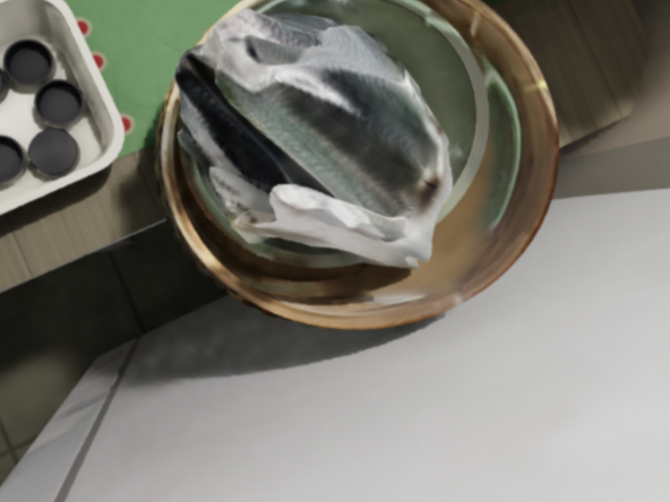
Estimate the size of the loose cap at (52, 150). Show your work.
True span ≈ 4.2 cm
Edges: (36, 134), (72, 170)
Span in the image = √((72 - 36)² + (170 - 134)²) = 51 px
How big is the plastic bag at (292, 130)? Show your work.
True span ≈ 16.3 cm
Edges: (180, 111), (449, 158)
Span in the image = √((449 - 180)² + (158 - 111)²) = 273 px
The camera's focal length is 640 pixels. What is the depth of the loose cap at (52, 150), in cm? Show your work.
Distance = focal length · true span / span in the image = 640 · 4.2 / 51 = 52.7 cm
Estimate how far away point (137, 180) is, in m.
0.57
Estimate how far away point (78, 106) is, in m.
0.56
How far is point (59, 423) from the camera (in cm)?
74.0
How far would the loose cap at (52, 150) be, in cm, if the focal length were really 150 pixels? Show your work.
Distance = focal length · true span / span in the image = 150 · 4.2 / 51 = 12.4 cm
